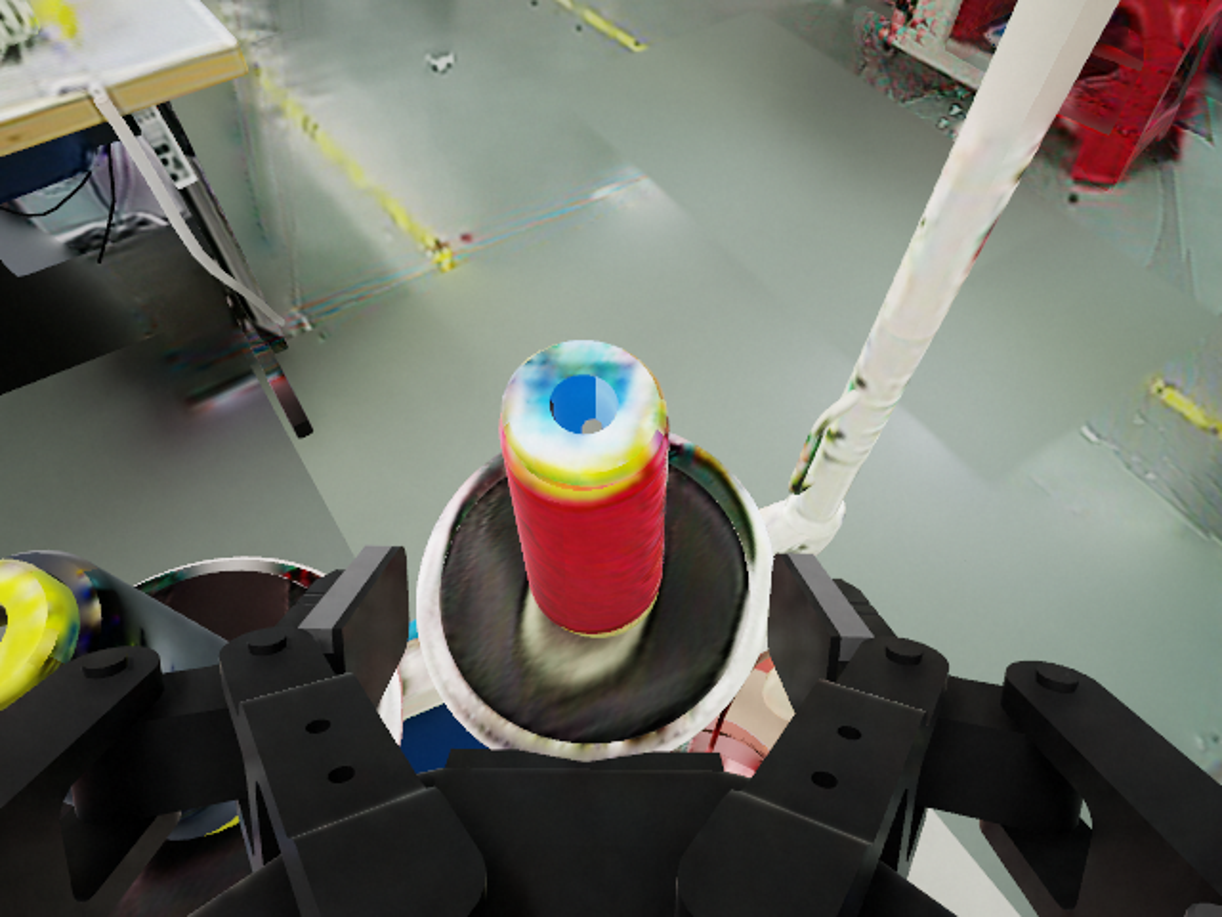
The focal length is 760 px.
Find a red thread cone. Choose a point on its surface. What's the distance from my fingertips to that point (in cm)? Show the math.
Where the fingertips would meet: pixel (590, 591), depth ≈ 15.3 cm
Red thread cone: pixel (575, 541), depth ≈ 19.4 cm
Forward = object depth − fingertip depth = 19.4 − 15.3 = 4.1 cm
Right of the fingertips ≈ -0.5 cm
Down from the fingertips ≈ -0.6 cm
Distance = √(forward² + right² + down²) = √(4.1² + (-0.5)² + (-0.6)²) = 4.2 cm
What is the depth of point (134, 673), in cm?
9.7
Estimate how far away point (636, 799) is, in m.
0.08
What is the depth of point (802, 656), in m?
0.13
